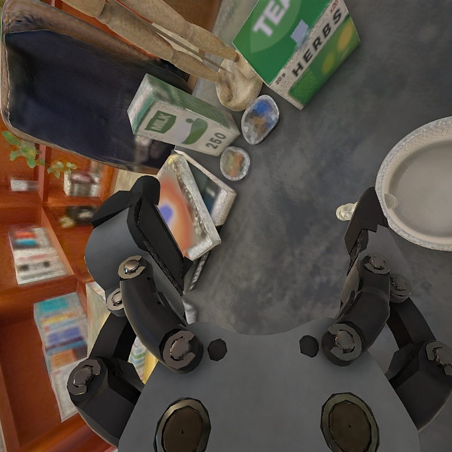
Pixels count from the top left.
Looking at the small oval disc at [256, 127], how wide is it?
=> 63 mm
